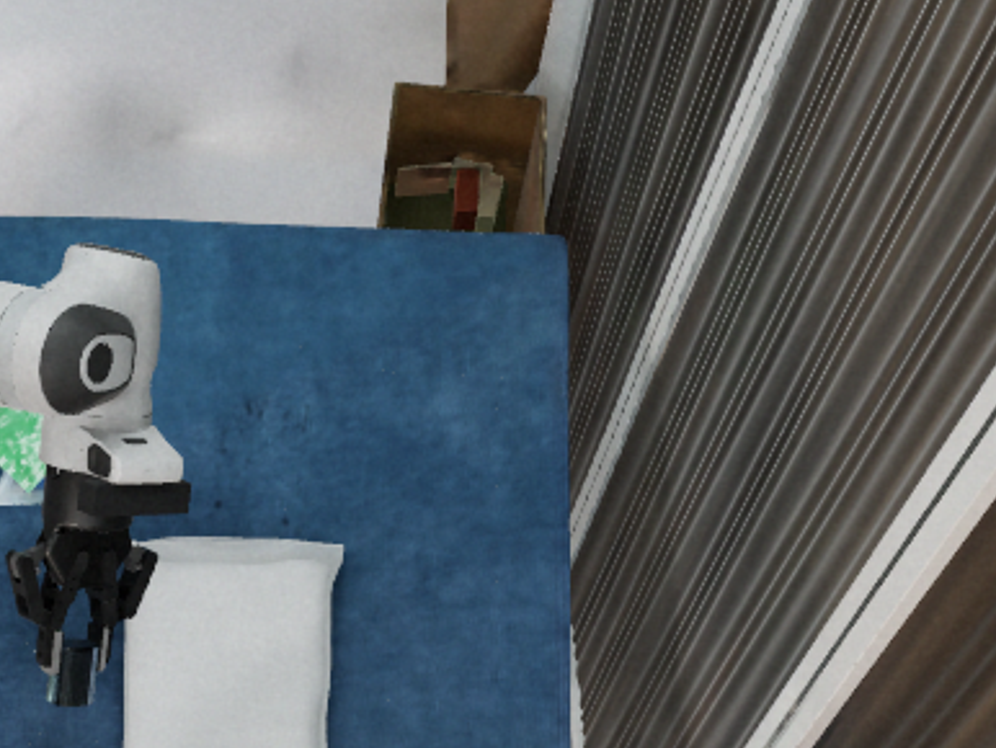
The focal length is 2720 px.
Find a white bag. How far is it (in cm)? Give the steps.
Position in the image: (210, 710)
Edges: (124, 688), (327, 692)
Size in the image = sqrt((327 - 124)**2 + (692 - 688)**2) = 203 px
True size ~ 17.6 cm
Distance from the camera = focal length * true size / size in the image = 2720 * 17.6 / 203 = 235.8 cm
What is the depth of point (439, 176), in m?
3.034
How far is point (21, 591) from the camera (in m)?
2.189
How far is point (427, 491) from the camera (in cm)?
244.6
